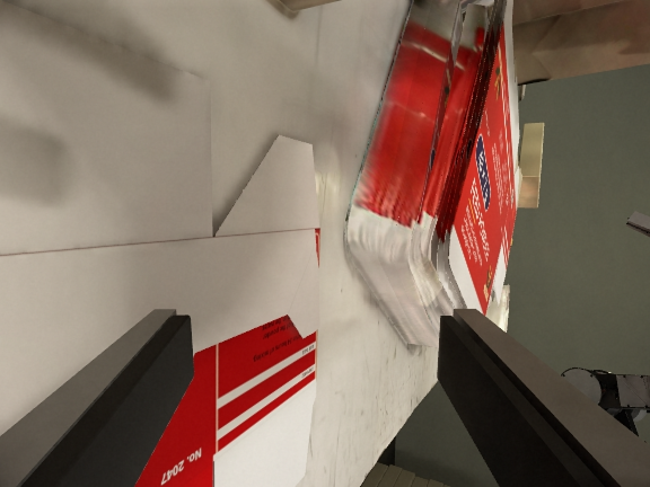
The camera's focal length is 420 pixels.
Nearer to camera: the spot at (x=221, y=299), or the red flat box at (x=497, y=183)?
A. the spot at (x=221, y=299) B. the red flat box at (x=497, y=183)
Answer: A.
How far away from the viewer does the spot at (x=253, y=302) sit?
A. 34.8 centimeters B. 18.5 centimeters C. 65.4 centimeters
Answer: B.
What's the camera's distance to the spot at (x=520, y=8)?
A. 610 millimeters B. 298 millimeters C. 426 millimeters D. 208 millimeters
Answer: C.
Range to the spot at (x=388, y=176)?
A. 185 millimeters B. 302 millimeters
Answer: B.
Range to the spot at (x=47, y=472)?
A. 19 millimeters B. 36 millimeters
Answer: B.
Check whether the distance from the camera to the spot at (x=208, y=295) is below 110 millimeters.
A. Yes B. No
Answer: B.
